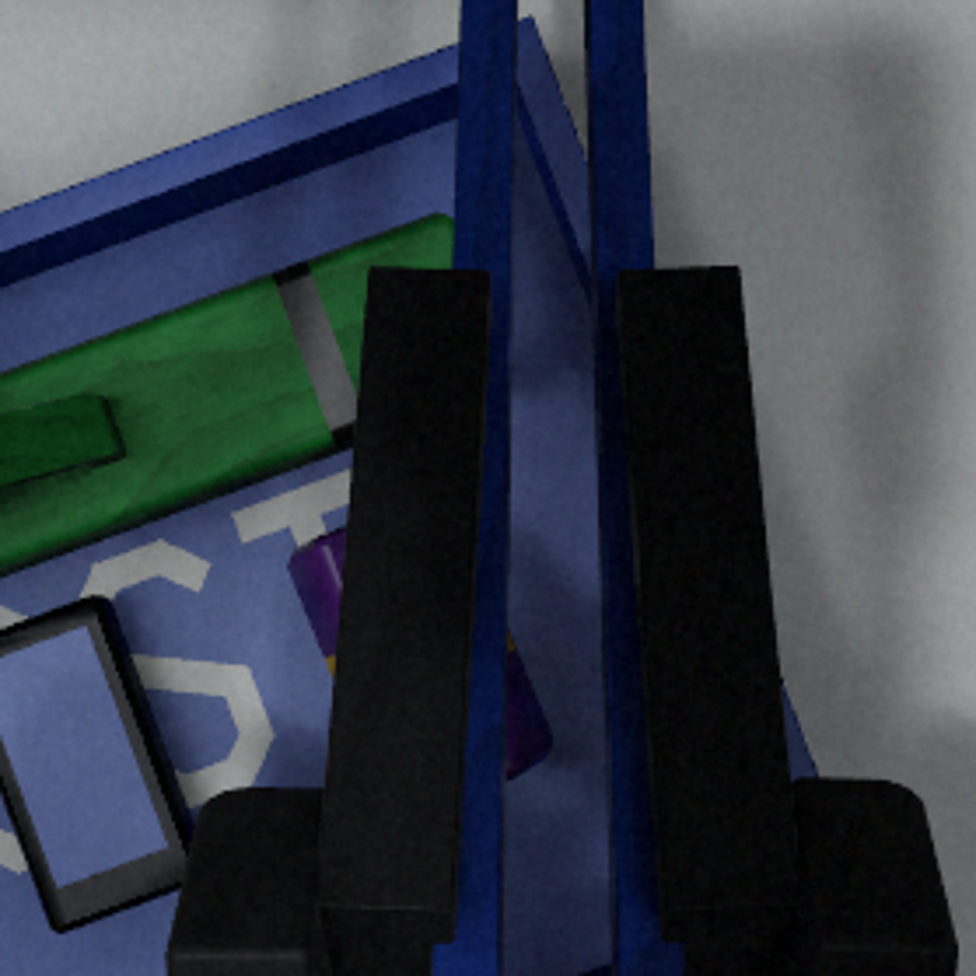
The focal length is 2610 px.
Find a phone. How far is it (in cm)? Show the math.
Pixel: (71, 753)
Edge pixels: (26, 619), (132, 905)
Span in the image = √((132 − 26)² + (905 − 619)²) = 305 px
Physical span ≈ 3.4 cm
Depth = focal length × physical span ÷ span in the image = 2610 × 3.4 ÷ 305 = 29.1 cm
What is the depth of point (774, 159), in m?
0.303
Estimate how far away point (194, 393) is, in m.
0.279
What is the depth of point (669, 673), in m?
0.157
